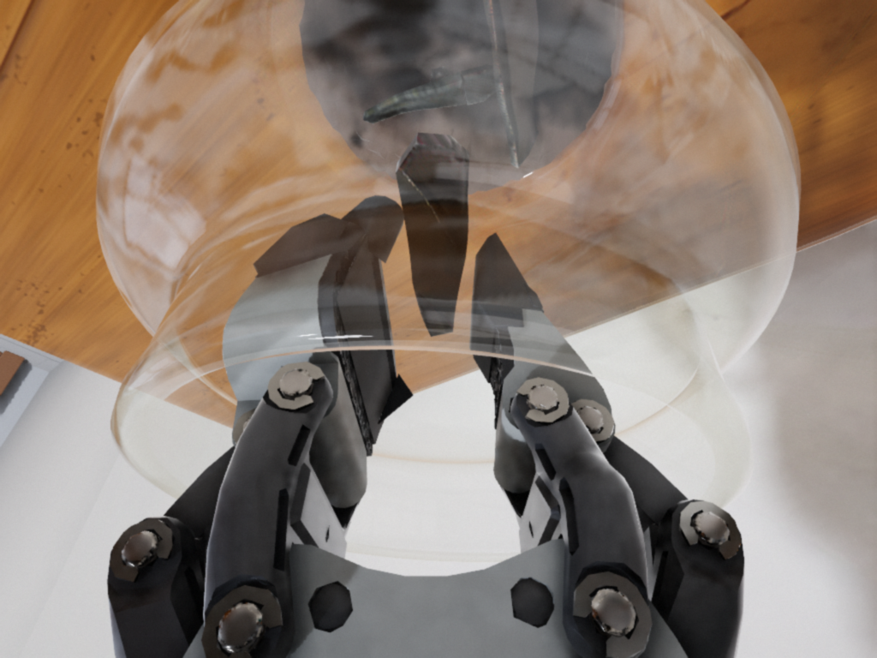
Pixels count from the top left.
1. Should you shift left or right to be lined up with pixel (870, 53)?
In this image, pixel (870, 53) sits on the gripper's right.
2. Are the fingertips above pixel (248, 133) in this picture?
No.
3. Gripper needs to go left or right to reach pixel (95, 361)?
To reach pixel (95, 361), the hand has to go left.
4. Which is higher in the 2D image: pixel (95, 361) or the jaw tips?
The jaw tips are higher in the 2D image.
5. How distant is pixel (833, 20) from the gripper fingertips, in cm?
Measured at the fingertips, my distance to pixel (833, 20) is 17cm.
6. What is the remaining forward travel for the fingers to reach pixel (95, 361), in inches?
The along-axis distance from the fingertips to pixel (95, 361) works out to 5in.
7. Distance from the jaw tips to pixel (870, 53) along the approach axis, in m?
Only counting the approach direction, pixel (870, 53) is forward of the fingertip plane by 0.09m.
